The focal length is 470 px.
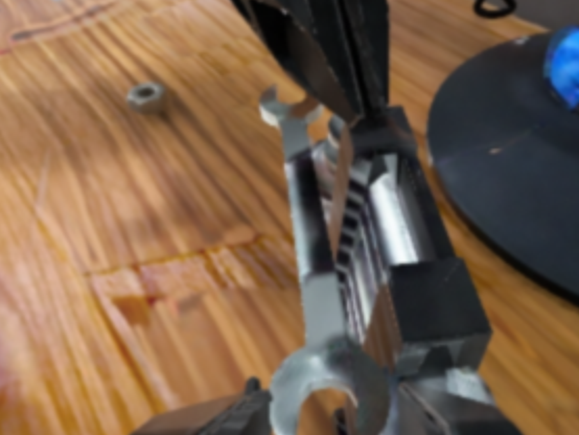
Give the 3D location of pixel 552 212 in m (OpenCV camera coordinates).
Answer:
(0.100, -0.002, 0.167)

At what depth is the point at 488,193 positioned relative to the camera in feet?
0.587

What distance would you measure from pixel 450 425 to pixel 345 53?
0.277ft

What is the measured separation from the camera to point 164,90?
250mm

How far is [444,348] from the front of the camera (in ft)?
0.280

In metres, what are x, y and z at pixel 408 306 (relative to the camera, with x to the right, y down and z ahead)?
(0.021, 0.015, 0.078)

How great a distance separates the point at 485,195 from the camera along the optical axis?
178 mm

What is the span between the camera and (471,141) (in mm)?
200

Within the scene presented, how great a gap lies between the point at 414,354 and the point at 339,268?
64 millimetres

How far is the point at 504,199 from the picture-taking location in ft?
0.575

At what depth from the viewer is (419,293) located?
3.13 inches

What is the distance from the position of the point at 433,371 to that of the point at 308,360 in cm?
2.5

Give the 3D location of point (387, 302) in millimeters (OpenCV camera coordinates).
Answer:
(19, 15, 83)

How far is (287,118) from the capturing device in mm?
124

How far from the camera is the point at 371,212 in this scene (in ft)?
0.368
